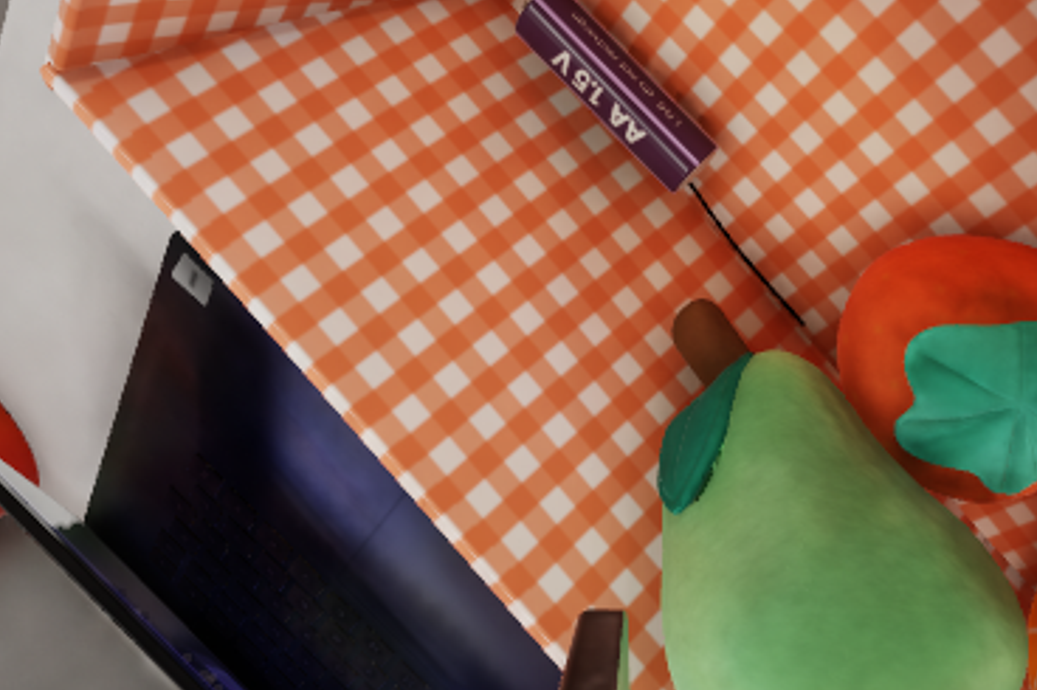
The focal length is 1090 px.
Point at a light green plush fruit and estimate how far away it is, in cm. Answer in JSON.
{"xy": [767, 666], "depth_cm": 17.8}
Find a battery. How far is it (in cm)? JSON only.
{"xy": [595, 74], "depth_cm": 22.7}
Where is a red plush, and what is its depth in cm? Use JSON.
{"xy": [1029, 330], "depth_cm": 18.8}
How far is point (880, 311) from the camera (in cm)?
20.2
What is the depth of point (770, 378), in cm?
19.9
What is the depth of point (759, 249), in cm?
24.6
